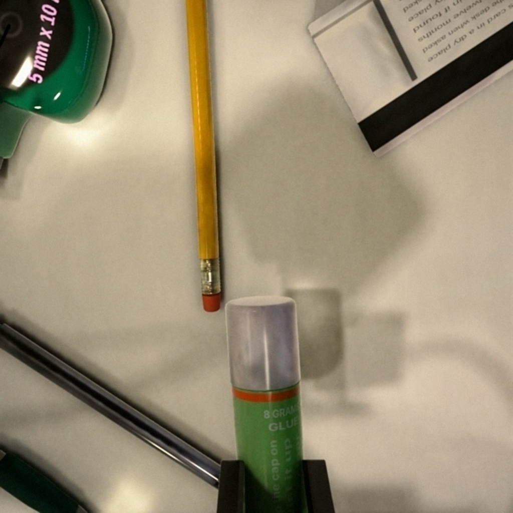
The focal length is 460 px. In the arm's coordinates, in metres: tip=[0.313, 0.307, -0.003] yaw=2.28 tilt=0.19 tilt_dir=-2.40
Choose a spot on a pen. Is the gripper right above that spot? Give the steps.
Pen: at (142, 430)
Where the gripper would land: (271, 459)
Offset right in the picture ≈ -0.050 m
Offset up in the picture ≈ -0.009 m, ignoring height (the point only appears above the landing spot because of the viewpoint)
Picture right, in the arm's axes = (cos(yaw), sin(yaw)) = (cos(2.28), sin(2.28)) = (-0.651, 0.759)
Picture up, in the arm's axes = (-sin(yaw), cos(yaw)) = (-0.759, -0.651)
Move = offset right × picture right + offset up × picture up = -0.050 × (-0.651, 0.759) + (-0.009) × (-0.759, -0.651) = (0.039, -0.032) m
New position = tip + move = (0.313, 0.307) + (0.039, -0.032) = (0.352, 0.275) m
Length of the move = √(0.039² + (-0.032)²) = 0.050 m
Lined up (within 0.02 m)? 0.050 ≥ 0.02, so no
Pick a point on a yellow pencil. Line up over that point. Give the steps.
Yellow pencil: at (211, 265)
Where the gripper would land: (271, 459)
Offset right in the picture ≈ -0.022 m
Offset up in the picture ≈ 0.057 m
Picture right, in the arm's axes = (cos(yaw), sin(yaw)) = (cos(2.28), sin(2.28)) = (-0.651, 0.759)
Picture up, in the arm's axes = (-sin(yaw), cos(yaw)) = (-0.759, -0.651)
Move = offset right × picture right + offset up × picture up = -0.022 × (-0.651, 0.759) + 0.057 × (-0.759, -0.651) = (-0.029, -0.054) m
New position = tip + move = (0.313, 0.307) + (-0.029, -0.054) = (0.284, 0.253) m
Length of the move = √((-0.029)² + (-0.054)²) = 0.061 m
Lined up to begin with (within 0.02 m)? 0.061 ≥ 0.02, so no
